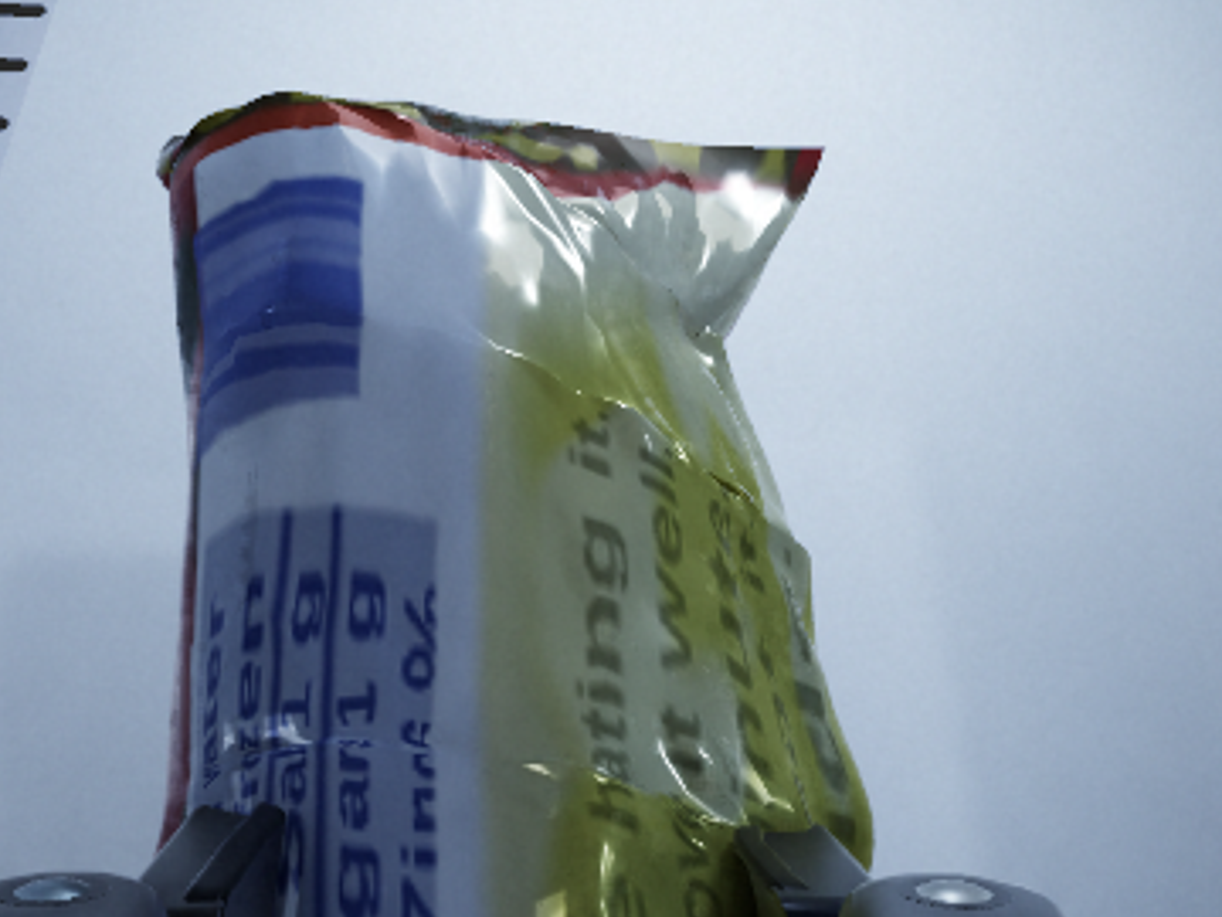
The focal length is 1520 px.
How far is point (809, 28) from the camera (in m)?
0.32
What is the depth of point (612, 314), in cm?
13.7
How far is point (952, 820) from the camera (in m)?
0.21
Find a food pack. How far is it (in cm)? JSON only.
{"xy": [466, 646], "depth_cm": 11.1}
